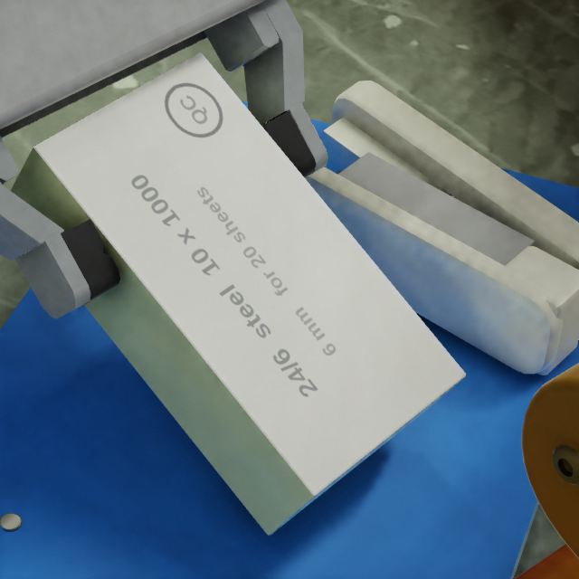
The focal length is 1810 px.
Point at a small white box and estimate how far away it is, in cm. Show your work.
Position in the image: (246, 236)
Edges: (93, 113), (368, 456)
Apparent size = √((368 - 93)² + (456 - 113)²) = 440 px
True size ≈ 11.0 cm
Depth = focal length × true size / apparent size = 1810 × 11.0 / 440 = 45.2 cm
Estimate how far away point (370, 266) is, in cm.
46.9
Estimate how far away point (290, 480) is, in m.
0.437
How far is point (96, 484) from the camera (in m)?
0.479
